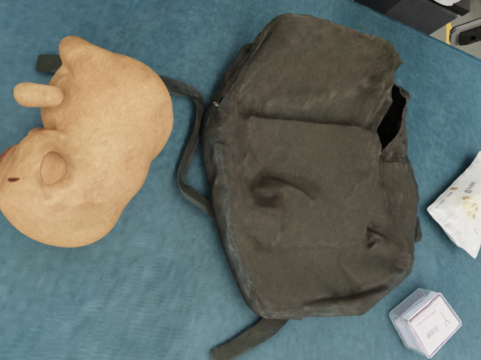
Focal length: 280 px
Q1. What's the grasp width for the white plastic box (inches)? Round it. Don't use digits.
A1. Four inches.

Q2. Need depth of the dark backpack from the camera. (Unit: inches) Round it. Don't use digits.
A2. Sixteen inches.

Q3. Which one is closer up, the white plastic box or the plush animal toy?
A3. The plush animal toy.

